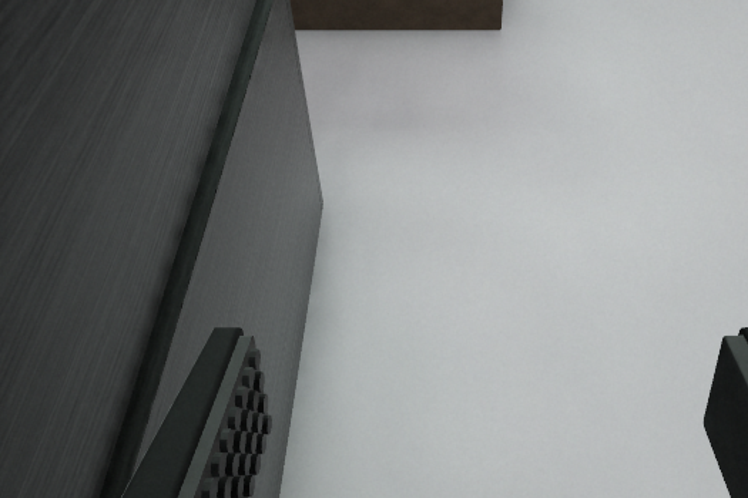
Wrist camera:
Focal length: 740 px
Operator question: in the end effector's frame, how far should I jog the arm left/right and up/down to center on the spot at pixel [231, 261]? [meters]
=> The alignment correction needed for the spot at pixel [231, 261] in gripper coordinates is 0.149 m to the left and 0.185 m down.
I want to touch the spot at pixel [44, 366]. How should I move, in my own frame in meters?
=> For the jaws to reach the spot at pixel [44, 366], they need to travel 0.146 m to the left, 0.089 m down and 0.086 m forward.
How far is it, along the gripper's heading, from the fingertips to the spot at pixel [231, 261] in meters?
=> The approach depth from the fingertips to the spot at pixel [231, 261] is about 0.285 m.
